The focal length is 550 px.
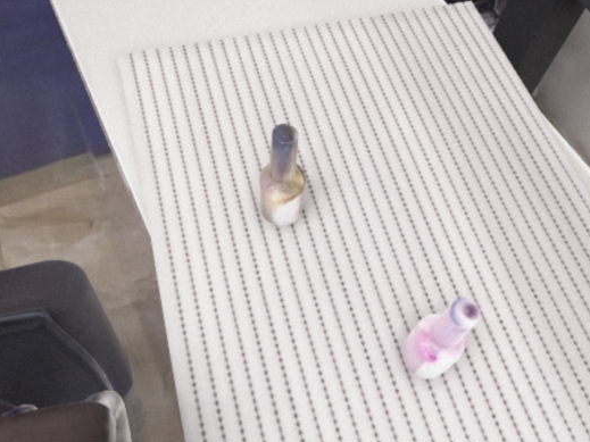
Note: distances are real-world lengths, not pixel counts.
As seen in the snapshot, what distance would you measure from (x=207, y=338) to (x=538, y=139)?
0.267 m

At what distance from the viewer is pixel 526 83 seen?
2.113 ft

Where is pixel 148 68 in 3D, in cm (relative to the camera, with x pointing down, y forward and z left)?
(-11.0, 40.0, 10.4)

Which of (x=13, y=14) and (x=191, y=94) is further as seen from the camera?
(x=13, y=14)

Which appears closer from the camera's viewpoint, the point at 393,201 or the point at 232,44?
the point at 393,201

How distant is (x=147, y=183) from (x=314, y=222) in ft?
0.353

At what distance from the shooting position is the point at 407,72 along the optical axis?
41.1cm

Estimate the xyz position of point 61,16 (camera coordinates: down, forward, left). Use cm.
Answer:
(-15.5, 42.4, 17.5)

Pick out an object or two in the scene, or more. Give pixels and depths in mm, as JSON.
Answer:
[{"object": "nail polish bottle", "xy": [425, 366], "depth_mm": 287}]

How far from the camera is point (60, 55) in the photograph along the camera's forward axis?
3.155 feet

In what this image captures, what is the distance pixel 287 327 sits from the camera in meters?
0.317

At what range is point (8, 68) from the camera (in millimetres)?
945

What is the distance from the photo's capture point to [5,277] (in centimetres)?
54.5

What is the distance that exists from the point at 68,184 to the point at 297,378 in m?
1.036

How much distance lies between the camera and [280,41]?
41.9cm

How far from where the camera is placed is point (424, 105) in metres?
0.397

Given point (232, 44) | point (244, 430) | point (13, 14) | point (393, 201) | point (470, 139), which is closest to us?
point (244, 430)

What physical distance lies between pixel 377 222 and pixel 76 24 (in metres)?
0.272
